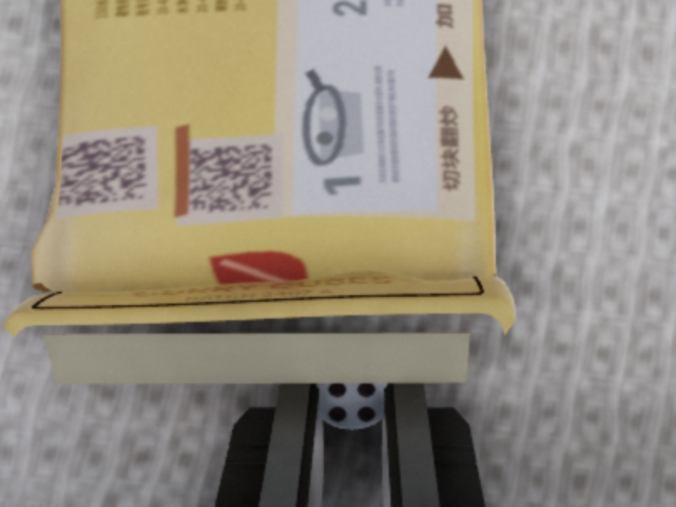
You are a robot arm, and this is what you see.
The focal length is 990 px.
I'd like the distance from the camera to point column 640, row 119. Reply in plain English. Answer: 183 mm from the camera.
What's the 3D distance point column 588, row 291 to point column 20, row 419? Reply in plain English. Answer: Approximately 105 mm.
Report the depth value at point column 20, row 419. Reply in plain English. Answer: About 181 mm from the camera.
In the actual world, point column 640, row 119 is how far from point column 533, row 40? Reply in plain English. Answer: About 25 mm, straight-line.
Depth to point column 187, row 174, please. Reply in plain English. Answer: Maybe 163 mm.
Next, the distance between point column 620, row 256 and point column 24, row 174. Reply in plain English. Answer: Approximately 111 mm.
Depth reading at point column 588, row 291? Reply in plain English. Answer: It's 180 mm away.
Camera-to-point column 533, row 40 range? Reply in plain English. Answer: The depth is 184 mm.
